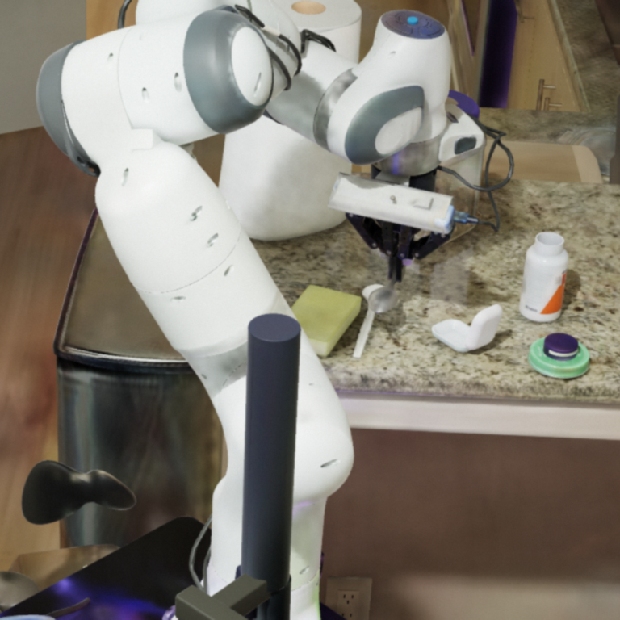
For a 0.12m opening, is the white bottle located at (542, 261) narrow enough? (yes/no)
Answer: yes
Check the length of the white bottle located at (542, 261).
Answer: 0.11m
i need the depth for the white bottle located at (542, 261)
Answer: 2.19m
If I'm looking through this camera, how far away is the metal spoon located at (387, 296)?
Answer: 2.15m
